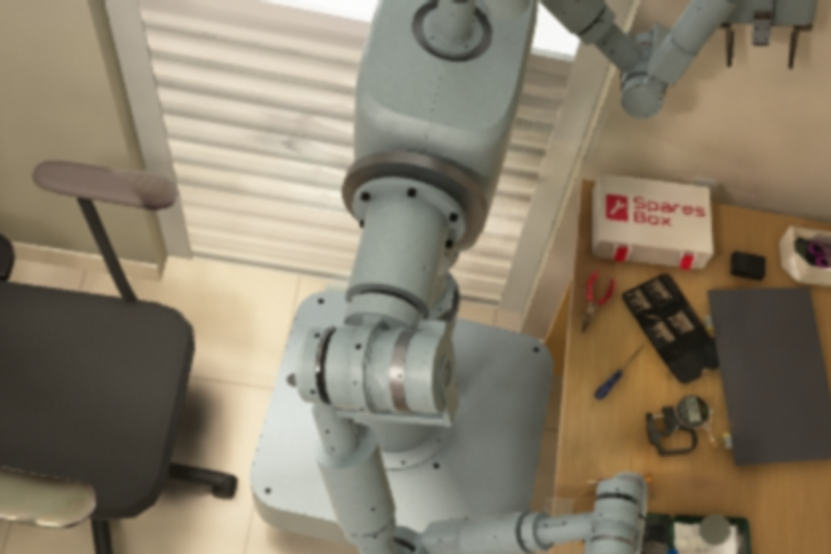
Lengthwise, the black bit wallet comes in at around 0.2 metres.
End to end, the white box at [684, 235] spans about 0.2 metres.
